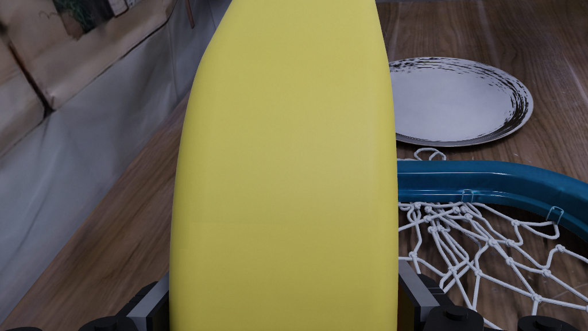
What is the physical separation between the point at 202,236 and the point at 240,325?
0.024 meters

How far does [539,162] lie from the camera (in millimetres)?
552

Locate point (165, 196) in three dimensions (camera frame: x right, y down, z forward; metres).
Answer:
(-0.162, 0.039, 0.571)

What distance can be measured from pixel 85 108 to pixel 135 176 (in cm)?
10.9

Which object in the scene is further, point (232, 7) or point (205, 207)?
point (232, 7)

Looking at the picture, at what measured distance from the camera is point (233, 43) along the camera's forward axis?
13.7cm

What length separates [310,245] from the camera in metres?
0.110

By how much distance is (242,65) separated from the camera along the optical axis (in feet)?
0.425

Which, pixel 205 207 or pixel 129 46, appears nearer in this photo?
pixel 205 207

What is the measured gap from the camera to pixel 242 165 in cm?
11.4

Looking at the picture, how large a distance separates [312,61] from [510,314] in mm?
360

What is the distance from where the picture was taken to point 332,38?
0.140 metres

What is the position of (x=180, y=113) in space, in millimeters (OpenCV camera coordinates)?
(-184, -84, 735)

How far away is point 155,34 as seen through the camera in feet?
2.155

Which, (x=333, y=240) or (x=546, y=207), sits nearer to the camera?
(x=333, y=240)

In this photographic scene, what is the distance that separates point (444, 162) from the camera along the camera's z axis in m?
0.477

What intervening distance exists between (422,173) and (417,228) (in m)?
0.060
